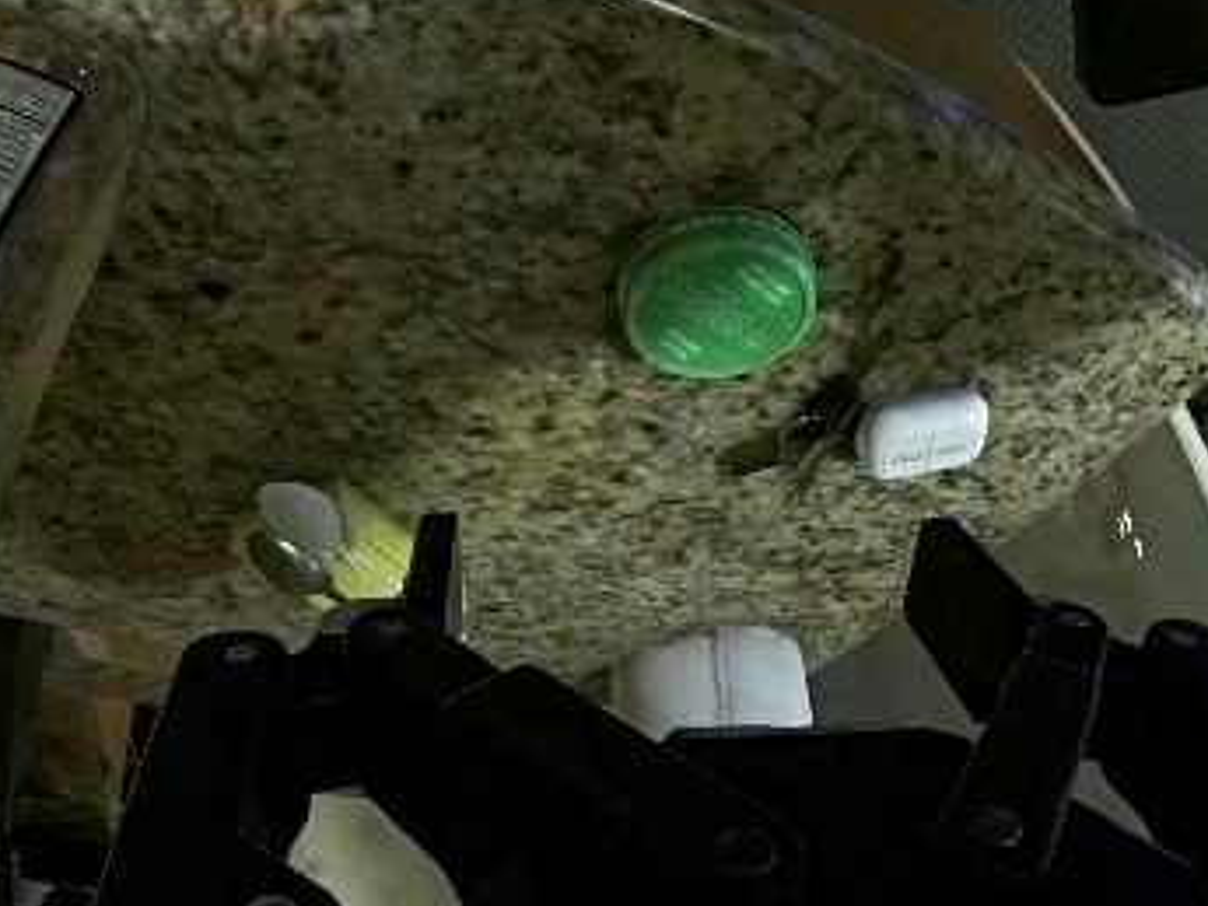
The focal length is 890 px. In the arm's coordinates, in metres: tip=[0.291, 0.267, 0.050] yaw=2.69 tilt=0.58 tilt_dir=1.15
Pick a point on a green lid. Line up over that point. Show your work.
Green lid: pixel (737, 281)
Spot straight below the gripper: (616, 120)
Error right in the image: about 0.044 m
Error up in the image: about -0.053 m
Image right, in the arm's axes = (cos(yaw), sin(yaw)) = (cos(2.69), sin(2.69)) = (-0.900, 0.436)
Image up, in the arm's axes = (-sin(yaw), cos(yaw)) = (-0.436, -0.900)
Move = error right * image right + error up * image up = 0.044 * (-0.900, 0.436) + (-0.053) * (-0.436, -0.900) = (-0.016, 0.067) m
Target = tip + move = (0.291, 0.267) + (-0.016, 0.067) = (0.275, 0.334) m
Length of the move = sqrt((-0.016)^2 + 0.067^2) = 0.069 m
Lined up before the move (within 0.02 m)? 0.069 >= 0.02, so no
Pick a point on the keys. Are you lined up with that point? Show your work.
Keys: pixel (838, 393)
Spot straight below the gripper: (616, 120)
Error right in the image: about 0.102 m
Error up in the image: about -0.118 m
Image right, in the arm's axes = (cos(yaw), sin(yaw)) = (cos(2.69), sin(2.69)) = (-0.900, 0.436)
Image up, in the arm's axes = (-sin(yaw), cos(yaw)) = (-0.436, -0.900)
Move = error right * image right + error up * image up = 0.102 * (-0.900, 0.436) + (-0.118) * (-0.436, -0.900) = (-0.040, 0.151) m
Target = tip + move = (0.291, 0.267) + (-0.040, 0.151) = (0.251, 0.418) m
Length of the move = sqrt((-0.040)^2 + 0.151^2) = 0.156 m
Lined up (within 0.02 m)? 0.156 >= 0.02, so no
